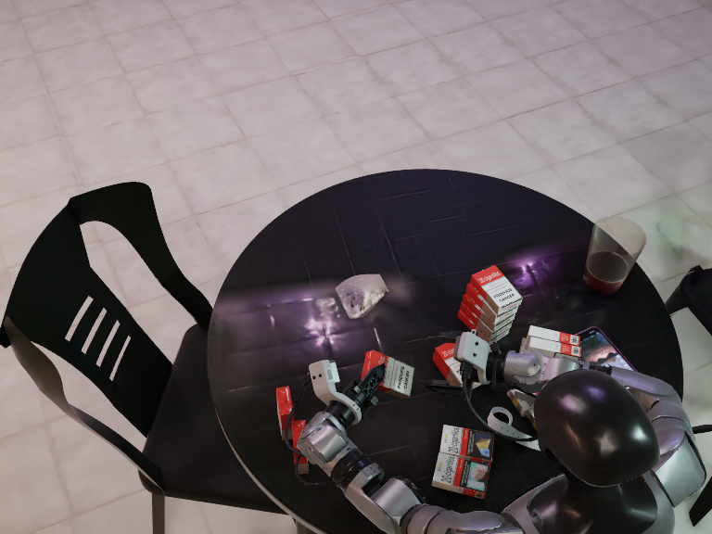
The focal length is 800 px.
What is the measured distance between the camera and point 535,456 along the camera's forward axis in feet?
4.684

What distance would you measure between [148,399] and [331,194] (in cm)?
62.2

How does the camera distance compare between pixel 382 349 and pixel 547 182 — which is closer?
pixel 382 349

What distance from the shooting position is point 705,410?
234.8 cm

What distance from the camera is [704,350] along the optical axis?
97.90 inches

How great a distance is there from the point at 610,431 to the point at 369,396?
0.531 meters

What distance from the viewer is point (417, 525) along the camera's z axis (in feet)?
3.525

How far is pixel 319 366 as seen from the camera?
131.0 cm

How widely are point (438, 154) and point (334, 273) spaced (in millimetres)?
1530

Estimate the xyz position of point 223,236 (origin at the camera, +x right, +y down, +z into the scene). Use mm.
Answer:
(-465, -106, 2828)

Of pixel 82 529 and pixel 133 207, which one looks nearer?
pixel 133 207

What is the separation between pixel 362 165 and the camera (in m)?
3.071

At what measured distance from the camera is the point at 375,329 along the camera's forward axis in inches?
63.05

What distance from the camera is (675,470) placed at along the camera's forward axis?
102.9cm

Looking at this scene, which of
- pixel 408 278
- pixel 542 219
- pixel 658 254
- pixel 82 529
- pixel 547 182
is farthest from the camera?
pixel 547 182

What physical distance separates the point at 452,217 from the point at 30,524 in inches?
54.60

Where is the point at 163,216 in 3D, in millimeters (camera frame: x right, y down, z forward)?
(-695, -182, 2898)
